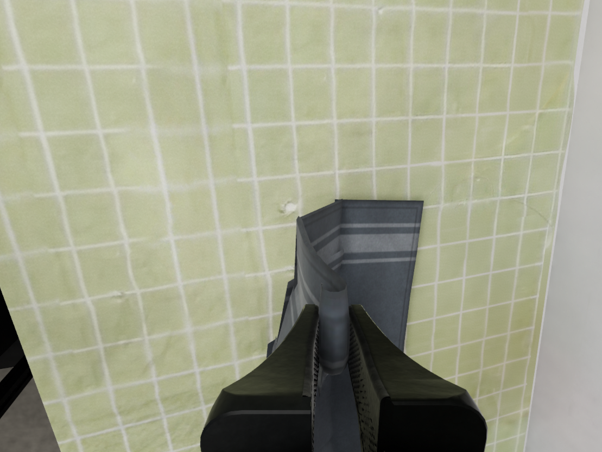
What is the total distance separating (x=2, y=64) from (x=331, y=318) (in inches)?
11.67

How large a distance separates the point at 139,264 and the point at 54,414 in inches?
6.63

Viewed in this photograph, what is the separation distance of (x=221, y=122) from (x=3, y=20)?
0.158m

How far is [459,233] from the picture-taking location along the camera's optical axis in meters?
0.369

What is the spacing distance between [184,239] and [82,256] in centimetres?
8.3

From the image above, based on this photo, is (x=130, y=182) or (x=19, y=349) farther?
(x=19, y=349)

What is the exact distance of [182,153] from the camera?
0.286 metres

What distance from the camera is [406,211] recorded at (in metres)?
0.340

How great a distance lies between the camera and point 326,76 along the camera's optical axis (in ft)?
0.955

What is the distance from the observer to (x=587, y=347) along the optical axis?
386 millimetres

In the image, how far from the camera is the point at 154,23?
255mm

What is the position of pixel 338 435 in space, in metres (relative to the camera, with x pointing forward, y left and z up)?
(0.406, -0.047, -0.254)

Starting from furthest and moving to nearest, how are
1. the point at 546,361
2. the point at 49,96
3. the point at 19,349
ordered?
the point at 19,349
the point at 546,361
the point at 49,96

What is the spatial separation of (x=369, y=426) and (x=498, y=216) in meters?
0.360

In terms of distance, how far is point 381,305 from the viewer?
0.366 meters

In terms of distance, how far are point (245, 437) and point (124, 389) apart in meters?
0.328

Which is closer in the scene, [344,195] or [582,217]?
[344,195]

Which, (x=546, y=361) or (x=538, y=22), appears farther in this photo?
(x=546, y=361)

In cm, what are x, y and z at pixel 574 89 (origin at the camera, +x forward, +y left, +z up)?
(34.7, -30.7, 15.4)

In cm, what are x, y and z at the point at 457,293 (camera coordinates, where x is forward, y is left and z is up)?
(39.3, -19.2, -8.1)

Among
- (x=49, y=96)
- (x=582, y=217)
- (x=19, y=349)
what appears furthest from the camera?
(x=19, y=349)

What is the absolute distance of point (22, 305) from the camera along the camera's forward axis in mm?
295

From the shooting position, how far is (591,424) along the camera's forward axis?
1.299ft
